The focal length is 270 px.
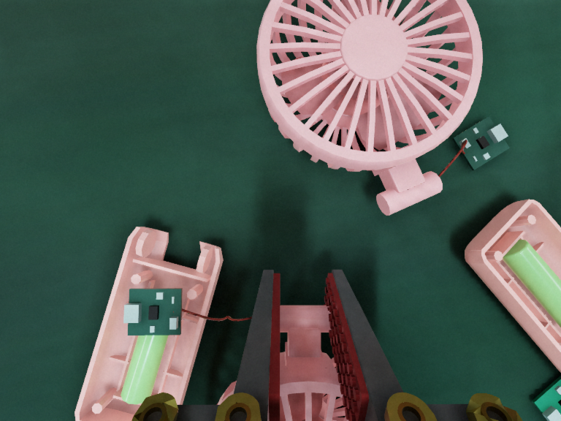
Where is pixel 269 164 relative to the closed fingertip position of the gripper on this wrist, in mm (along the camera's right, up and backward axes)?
(-16, 65, -24)

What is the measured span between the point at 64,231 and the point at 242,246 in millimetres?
97

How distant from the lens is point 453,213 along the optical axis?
0.489 ft

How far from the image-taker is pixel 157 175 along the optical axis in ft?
0.484

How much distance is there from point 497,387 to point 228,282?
0.156m

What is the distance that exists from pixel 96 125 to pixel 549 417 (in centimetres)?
28.5

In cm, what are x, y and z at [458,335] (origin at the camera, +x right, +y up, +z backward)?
(9.7, -6.8, -14.5)

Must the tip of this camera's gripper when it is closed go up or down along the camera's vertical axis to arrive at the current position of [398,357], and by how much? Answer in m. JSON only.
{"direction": "down", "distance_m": 0.040}

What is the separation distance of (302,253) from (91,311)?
0.382 ft

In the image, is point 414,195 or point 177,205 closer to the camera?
point 414,195

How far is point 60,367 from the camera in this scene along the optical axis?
14.1cm

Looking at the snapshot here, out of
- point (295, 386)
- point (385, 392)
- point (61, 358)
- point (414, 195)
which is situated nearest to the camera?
point (385, 392)

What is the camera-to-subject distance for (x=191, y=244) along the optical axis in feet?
0.478

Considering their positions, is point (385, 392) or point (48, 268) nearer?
point (385, 392)

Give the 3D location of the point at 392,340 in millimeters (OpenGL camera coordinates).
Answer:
(61, -70, -145)

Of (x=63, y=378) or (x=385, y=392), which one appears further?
(x=63, y=378)

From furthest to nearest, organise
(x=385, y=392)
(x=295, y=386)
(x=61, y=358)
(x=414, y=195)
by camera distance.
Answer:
(x=61, y=358) → (x=414, y=195) → (x=295, y=386) → (x=385, y=392)

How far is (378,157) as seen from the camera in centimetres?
10.5

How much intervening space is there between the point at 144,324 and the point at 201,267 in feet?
0.120

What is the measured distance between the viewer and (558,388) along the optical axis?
140 millimetres

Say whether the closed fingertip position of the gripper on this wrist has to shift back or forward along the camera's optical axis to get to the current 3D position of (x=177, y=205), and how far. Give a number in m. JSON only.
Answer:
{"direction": "forward", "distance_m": 0.022}

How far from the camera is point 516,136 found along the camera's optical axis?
15.2cm

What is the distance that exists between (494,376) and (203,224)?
0.178 meters

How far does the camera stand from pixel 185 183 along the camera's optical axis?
147 mm

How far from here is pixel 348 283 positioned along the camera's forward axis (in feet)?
0.373

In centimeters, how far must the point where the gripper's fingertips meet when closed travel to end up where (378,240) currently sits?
5.5

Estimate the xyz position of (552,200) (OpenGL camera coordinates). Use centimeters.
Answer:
(15.3, 0.6, -15.1)
